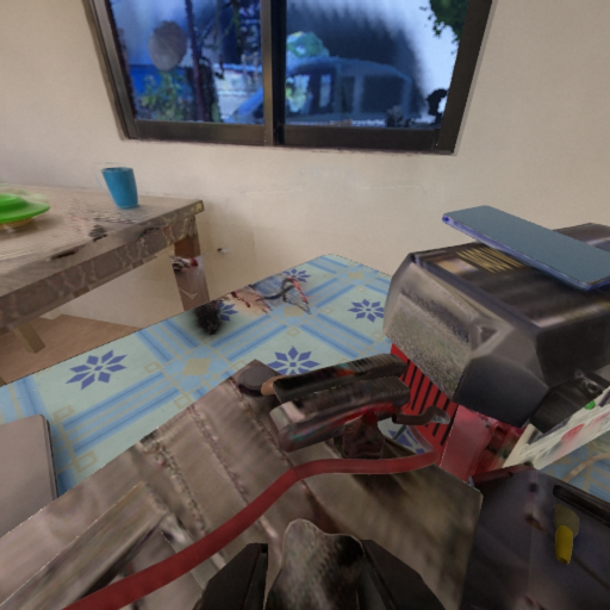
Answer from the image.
Estimate the distance between the camera and the black housing at pixel [496, 313]. Reply in plain English.
The black housing at pixel [496, 313] lies at roughly 0.207 m from the camera.
Estimate the distance between the camera and the smartphone at pixel [570, 260]. Reply in plain English.
The smartphone at pixel [570, 260] lies at roughly 0.262 m from the camera.
Estimate the distance between the camera and the blue cup at pixel [125, 180]. Reply in plain English.
The blue cup at pixel [125, 180] lies at roughly 0.939 m from the camera.
Estimate the distance between the camera and the black clamp at pixel [334, 396]. Reply in plain English.
The black clamp at pixel [334, 396] lies at roughly 0.128 m from the camera.
Estimate the distance between the camera and the spot at pixel [529, 478]. Reply in plain English.
The spot at pixel [529, 478] lies at roughly 0.171 m from the camera.
Estimate the distance between the camera and the spot at pixel [440, 607]. Reply in plain English.
The spot at pixel [440, 607] lies at roughly 0.042 m from the camera.
Estimate depth: the spot at pixel [224, 427]. Reply in plain English.
Seen from the camera, the spot at pixel [224, 427] lies at a depth of 0.144 m.
